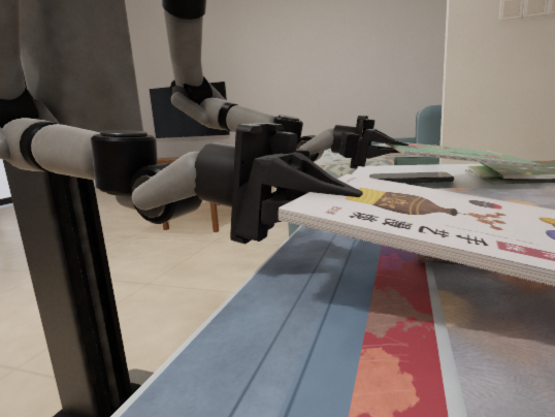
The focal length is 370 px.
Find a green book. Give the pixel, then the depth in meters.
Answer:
(419, 151), 0.647 meters

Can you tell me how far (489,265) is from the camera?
7.88 inches

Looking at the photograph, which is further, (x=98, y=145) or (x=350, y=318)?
(x=98, y=145)

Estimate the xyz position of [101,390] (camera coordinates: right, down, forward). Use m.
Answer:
(-0.368, 0.382, 0.780)

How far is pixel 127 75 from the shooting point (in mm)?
678

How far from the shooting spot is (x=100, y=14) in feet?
2.04

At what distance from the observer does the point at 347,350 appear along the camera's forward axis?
0.22 meters

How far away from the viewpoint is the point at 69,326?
743mm

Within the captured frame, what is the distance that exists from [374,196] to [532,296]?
13.5 cm

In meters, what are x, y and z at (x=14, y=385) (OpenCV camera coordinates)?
(-0.958, 0.647, 1.363)

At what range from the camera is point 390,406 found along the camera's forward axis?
0.18m

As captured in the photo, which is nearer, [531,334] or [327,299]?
[531,334]

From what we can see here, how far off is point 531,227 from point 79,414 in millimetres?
917

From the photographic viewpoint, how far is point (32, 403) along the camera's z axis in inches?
49.82

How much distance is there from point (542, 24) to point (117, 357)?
1991 mm

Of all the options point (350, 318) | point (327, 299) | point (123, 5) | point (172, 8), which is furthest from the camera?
point (172, 8)

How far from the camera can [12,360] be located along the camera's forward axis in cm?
151.7

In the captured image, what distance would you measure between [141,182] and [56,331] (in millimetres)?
580
